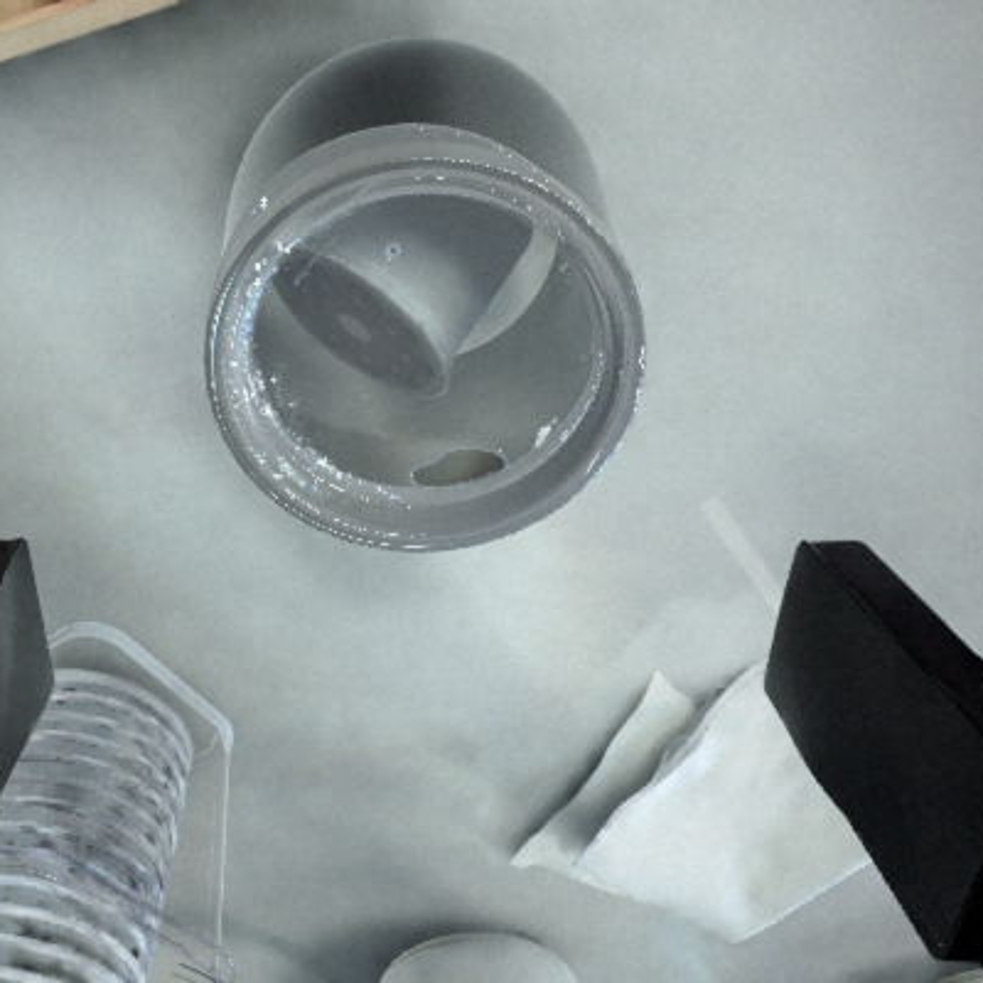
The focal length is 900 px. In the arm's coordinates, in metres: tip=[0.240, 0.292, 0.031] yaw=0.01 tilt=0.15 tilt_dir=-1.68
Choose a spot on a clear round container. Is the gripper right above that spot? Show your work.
Clear round container: at (382, 360)
Where the gripper would land: (400, 351)
Error right in the image: about -0.003 m
Error up in the image: about -0.002 m
Image right, in the arm's axes = (cos(yaw), sin(yaw)) = (cos(0.01), sin(0.01)) = (1.000, 0.010)
Image up, in the arm's axes = (-sin(yaw), cos(yaw)) = (-0.010, 1.000)
Move = error right * image right + error up * image up = -0.003 * (1.000, 0.010) + (-0.002) * (-0.010, 1.000) = (-0.003, -0.002) m
Goal = tip + move = (0.240, 0.292) + (-0.003, -0.002) = (0.237, 0.290) m
Length of the move = sqrt((-0.003)^2 + (-0.002)^2) = 0.004 m
Lined up (within 0.02 m)? 0.004 < 0.02, so yes
